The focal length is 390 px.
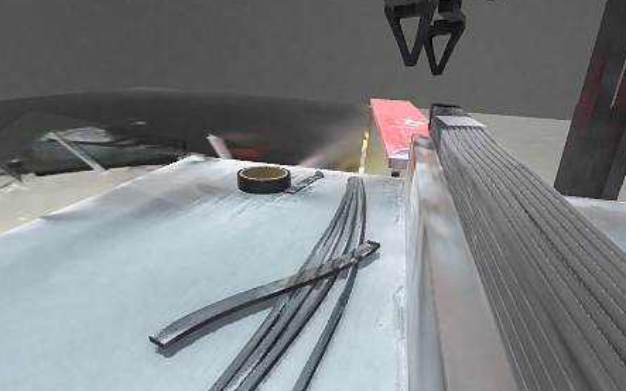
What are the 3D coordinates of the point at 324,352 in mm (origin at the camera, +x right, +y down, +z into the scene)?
(10, 117, 277)

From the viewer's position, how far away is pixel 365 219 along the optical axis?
50.6 cm

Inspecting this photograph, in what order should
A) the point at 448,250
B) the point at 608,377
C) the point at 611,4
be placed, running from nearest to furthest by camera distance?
the point at 608,377
the point at 448,250
the point at 611,4

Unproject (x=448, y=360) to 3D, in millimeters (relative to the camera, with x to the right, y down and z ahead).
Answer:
(60, 73, 157)

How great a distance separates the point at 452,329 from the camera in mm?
178

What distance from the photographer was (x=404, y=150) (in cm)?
93.4

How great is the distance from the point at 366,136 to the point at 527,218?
1.734 meters

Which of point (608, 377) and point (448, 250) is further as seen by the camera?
point (448, 250)

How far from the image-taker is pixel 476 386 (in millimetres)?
144

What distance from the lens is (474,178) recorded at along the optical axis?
0.321 metres

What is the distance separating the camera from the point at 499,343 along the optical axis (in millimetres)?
169

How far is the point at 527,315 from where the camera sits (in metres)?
0.165

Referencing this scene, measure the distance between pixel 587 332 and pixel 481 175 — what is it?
0.214 metres

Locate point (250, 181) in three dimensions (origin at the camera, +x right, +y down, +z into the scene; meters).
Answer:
(-0.087, -0.017, 0.608)

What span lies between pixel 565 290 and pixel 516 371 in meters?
0.047

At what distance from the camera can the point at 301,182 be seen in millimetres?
658

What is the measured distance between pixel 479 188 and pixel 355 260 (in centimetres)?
14.8

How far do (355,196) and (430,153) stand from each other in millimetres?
128

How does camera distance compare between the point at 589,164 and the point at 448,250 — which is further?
the point at 589,164

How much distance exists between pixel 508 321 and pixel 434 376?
56mm

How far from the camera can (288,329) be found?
0.298 metres

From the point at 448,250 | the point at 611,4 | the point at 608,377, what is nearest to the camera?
the point at 608,377
